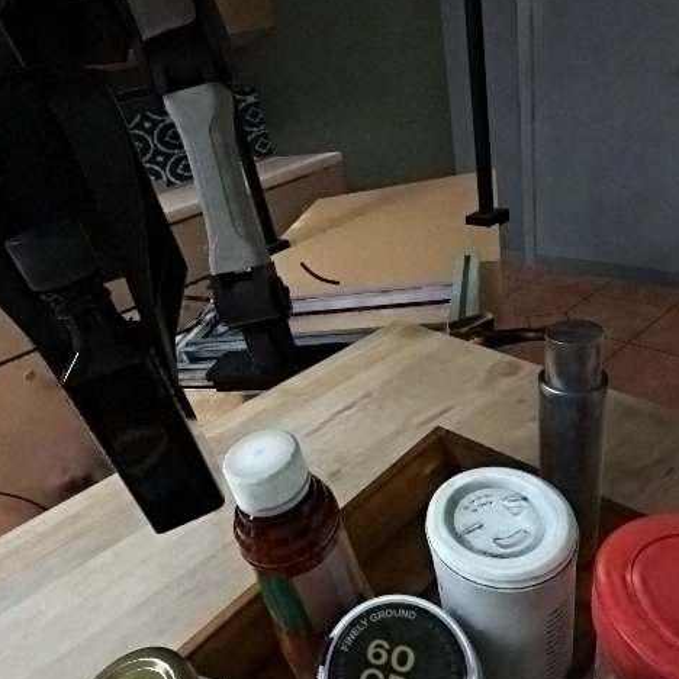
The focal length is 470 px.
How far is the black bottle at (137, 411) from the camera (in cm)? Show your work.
Real size: about 12.7 cm
Edge pixels: (58, 287), (203, 516)
Apparent size = sqrt((203 - 58)^2 + (516 - 287)^2) = 271 px
Depth = focal length * real size / apparent size = 470 * 12.7 / 271 = 22.0 cm
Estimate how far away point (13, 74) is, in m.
0.177
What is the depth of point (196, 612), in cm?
29.7
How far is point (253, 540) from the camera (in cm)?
17.3
